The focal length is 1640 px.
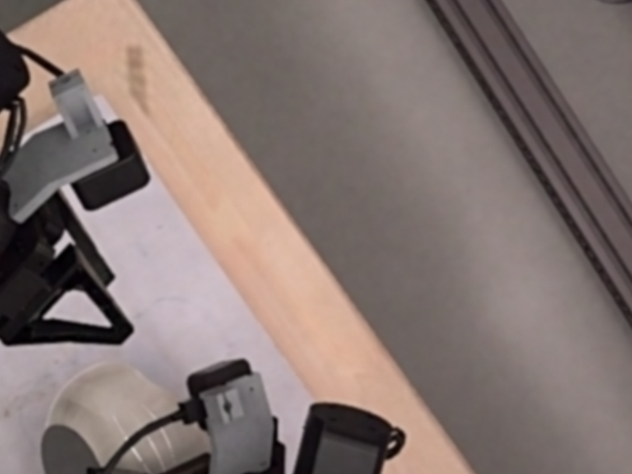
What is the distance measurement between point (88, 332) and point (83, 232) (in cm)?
6.6

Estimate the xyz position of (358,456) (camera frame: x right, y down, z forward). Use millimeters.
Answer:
(27, 138, 1034)

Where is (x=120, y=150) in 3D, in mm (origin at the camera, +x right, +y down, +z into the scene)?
(-108, -48, 905)

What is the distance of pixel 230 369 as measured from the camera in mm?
1124

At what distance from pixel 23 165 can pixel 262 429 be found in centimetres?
29.7

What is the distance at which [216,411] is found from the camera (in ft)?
3.544

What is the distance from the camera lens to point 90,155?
897 millimetres

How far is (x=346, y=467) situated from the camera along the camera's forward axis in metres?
1.035

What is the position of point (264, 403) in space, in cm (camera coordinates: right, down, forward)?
(-3.5, 11.4, 113.1)

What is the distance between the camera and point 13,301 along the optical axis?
0.902 m

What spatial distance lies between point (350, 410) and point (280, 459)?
99 millimetres

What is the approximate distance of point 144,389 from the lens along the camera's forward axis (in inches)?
46.54

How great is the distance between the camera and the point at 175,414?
43.14 inches

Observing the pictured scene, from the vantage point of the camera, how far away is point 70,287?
0.918 m

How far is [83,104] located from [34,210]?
0.067 meters

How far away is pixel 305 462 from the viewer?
106.3 centimetres
